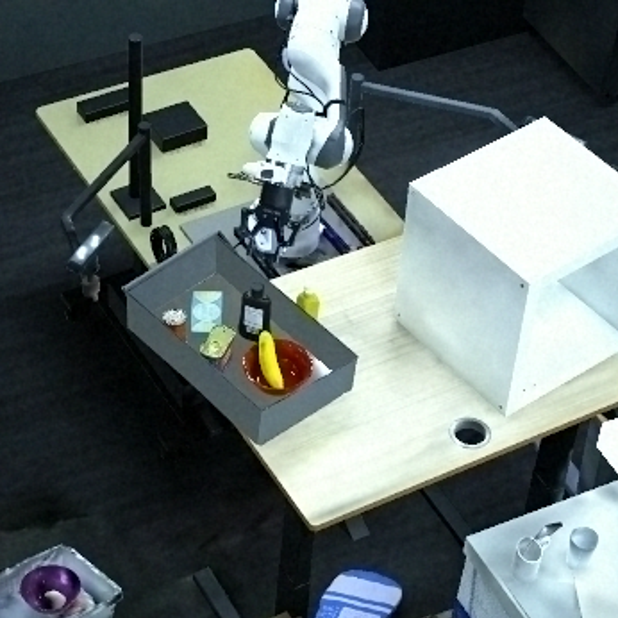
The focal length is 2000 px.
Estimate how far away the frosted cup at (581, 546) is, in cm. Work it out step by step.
Real size: about 9.8 cm
Edge pixels: (572, 569), (589, 527)
Apparent size = sqrt((589 - 572)^2 + (569 - 527)^2) = 45 px
Distance from the camera = focal length * real size / apparent size = 2000 * 9.8 / 45 = 435.6 cm
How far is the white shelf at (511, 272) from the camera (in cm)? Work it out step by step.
Real size: about 57.5 cm
Edge pixels: (437, 355), (608, 166)
Apparent size = sqrt((608 - 437)^2 + (355 - 166)^2) = 255 px
Distance from the camera = focal length * real size / apparent size = 2000 * 57.5 / 255 = 451.0 cm
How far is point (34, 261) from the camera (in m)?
6.265
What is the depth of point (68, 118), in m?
5.502
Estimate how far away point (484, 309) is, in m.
4.380
